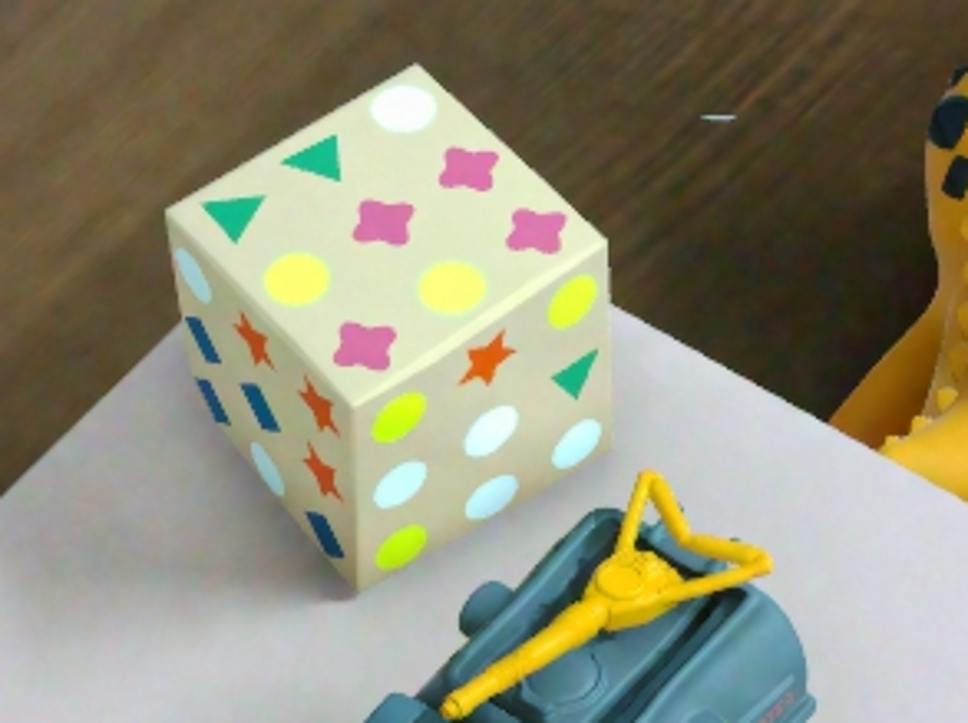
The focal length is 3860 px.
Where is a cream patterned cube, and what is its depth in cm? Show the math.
Pixel: (365, 407)
Edges: (292, 135), (511, 507)
Size in the image = √((511 − 292)² + (507 − 135)²) = 432 px
Real size ≈ 7.7 cm
Depth = focal length × real size ÷ size in the image = 3860 × 7.7 ÷ 432 = 68.8 cm
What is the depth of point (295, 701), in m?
0.679
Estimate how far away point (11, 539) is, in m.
0.703
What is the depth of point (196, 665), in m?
0.685
